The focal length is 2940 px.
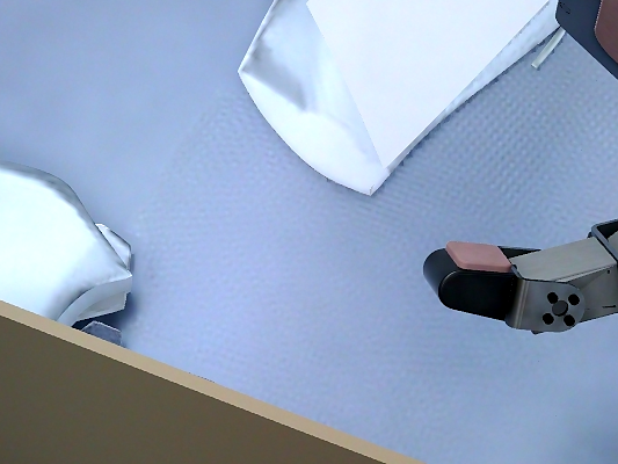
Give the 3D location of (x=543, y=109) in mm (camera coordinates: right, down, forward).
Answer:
(97, -51, 1222)

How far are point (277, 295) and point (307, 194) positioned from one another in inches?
1.82

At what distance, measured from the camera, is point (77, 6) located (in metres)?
1.221

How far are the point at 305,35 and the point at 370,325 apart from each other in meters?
0.130

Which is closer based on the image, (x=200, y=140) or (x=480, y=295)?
(x=480, y=295)

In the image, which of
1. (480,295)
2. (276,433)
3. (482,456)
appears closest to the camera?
(276,433)

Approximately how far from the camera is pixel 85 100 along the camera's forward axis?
120.5 centimetres

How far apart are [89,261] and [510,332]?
0.565 feet

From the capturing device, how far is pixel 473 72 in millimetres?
1221

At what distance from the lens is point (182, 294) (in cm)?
117.6

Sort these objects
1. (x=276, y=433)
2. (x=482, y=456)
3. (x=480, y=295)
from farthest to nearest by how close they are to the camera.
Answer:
1. (x=482, y=456)
2. (x=480, y=295)
3. (x=276, y=433)

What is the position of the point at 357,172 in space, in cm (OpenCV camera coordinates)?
(2.0, -2.4, 120.0)

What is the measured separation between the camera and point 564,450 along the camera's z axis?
116.5 cm

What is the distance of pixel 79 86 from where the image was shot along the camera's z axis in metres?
1.207

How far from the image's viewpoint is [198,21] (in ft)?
4.015

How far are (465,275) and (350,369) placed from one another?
12.1 cm

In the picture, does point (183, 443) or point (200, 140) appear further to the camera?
point (200, 140)

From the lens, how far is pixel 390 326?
1178 millimetres

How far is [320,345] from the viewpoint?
3.847 feet

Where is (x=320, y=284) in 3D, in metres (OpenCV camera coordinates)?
(0.005, 0.021, 1.183)

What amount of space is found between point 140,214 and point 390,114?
112 millimetres

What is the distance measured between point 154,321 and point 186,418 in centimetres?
37.1

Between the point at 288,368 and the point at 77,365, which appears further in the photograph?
the point at 288,368
